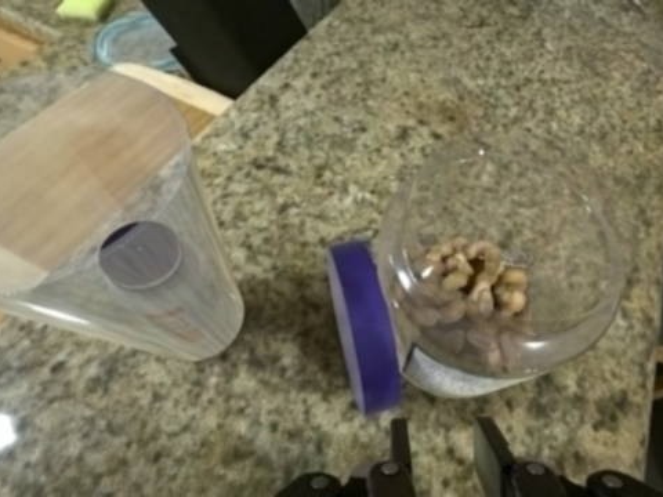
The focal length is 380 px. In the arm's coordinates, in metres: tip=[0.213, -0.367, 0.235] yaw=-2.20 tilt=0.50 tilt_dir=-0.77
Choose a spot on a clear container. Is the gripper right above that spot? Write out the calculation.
Clear container: at (491, 213)
Going straight down, the gripper lands at: (403, 453)
Error right in the picture ≈ 0.059 m
Error up in the picture ≈ 0.153 m
Picture right, in the arm's axes = (cos(yaw), sin(yaw)) = (cos(-2.20), sin(-2.20)) = (-0.589, -0.808)
Picture up, in the arm's axes = (-sin(yaw), cos(yaw)) = (0.808, -0.589)
Move = error right × picture right + error up × picture up = 0.059 × (-0.589, -0.808) + 0.153 × (0.808, -0.589) = (0.089, -0.138) m
Goal = tip + move = (0.213, -0.367) + (0.089, -0.138) = (0.302, -0.505) m
Length of the move = √(0.089² + (-0.138)²) = 0.164 m
Lined up (within 0.02 m)? 0.164 ≥ 0.02, so no
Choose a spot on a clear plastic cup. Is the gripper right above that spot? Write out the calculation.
Clear plastic cup: at (89, 166)
Going straight down, the gripper lands at: (403, 453)
Error right in the picture ≈ -0.186 m
Error up in the picture ≈ 0.135 m
Picture right, in the arm's axes = (cos(yaw), sin(yaw)) = (cos(-2.20), sin(-2.20)) = (-0.589, -0.808)
Picture up, in the arm's axes = (-sin(yaw), cos(yaw)) = (0.808, -0.589)
Move = error right × picture right + error up × picture up = -0.186 × (-0.589, -0.808) + 0.135 × (0.808, -0.589) = (0.219, 0.071) m
Goal = tip + move = (0.213, -0.367) + (0.219, 0.071) = (0.432, -0.296) m
Length of the move = √(0.219² + 0.071²) = 0.230 m
Lined up (within 0.02 m)? 0.230 ≥ 0.02, so no
